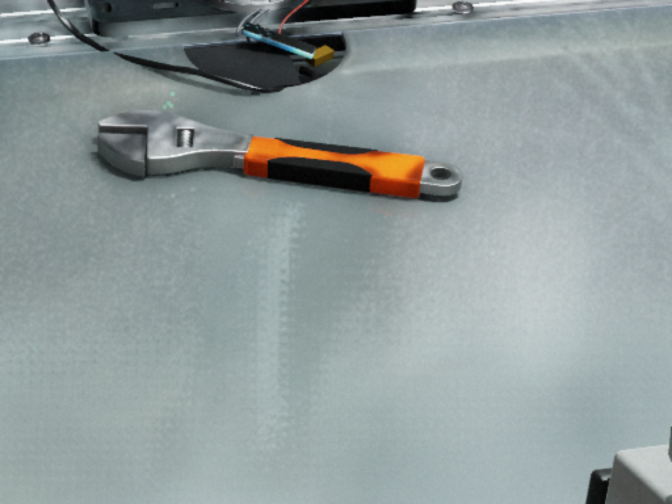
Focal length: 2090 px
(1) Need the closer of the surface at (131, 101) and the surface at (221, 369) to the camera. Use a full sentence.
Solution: Of the surface at (131, 101) and the surface at (221, 369), the lower depth value goes to the surface at (221, 369).
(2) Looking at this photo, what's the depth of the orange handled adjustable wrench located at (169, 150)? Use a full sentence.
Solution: Looking through the camera, the orange handled adjustable wrench located at (169, 150) is about 1.126 m away.
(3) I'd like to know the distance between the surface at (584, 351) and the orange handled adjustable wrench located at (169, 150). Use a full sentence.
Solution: Between the surface at (584, 351) and the orange handled adjustable wrench located at (169, 150), the distance is 0.255 m.
